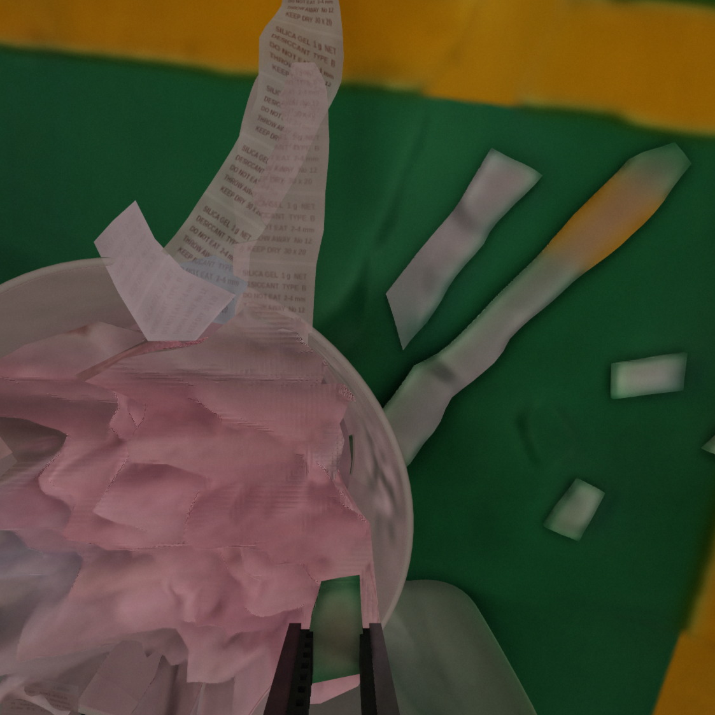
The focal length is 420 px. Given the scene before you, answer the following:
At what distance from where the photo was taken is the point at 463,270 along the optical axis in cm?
21.8

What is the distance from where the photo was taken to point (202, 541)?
0.439ft

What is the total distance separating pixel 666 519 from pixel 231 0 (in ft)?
1.163

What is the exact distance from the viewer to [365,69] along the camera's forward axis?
0.651ft

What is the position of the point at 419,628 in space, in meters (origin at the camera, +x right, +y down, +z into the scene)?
(0.033, 0.148, 0.226)

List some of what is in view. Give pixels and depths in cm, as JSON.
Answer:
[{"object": "long white strip", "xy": [454, 372], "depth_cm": 22.0}, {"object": "loose white scrap", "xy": [574, 524], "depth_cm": 24.7}, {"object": "short dropped strip", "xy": [418, 306], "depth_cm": 21.9}]

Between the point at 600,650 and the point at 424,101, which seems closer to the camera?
the point at 424,101

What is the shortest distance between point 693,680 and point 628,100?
352 millimetres

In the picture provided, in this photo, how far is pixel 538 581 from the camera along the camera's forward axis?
0.259 metres

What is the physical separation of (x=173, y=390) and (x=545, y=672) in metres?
0.300

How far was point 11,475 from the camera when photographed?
16.8 cm

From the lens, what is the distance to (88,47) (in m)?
0.193

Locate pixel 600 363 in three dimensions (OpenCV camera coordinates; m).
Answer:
(0.130, 0.004, 0.231)

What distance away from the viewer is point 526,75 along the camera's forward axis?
201 mm

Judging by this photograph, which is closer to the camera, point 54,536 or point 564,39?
point 54,536

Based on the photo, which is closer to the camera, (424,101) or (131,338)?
(131,338)

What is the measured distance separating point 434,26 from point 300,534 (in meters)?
0.228

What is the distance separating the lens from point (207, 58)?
7.70 inches
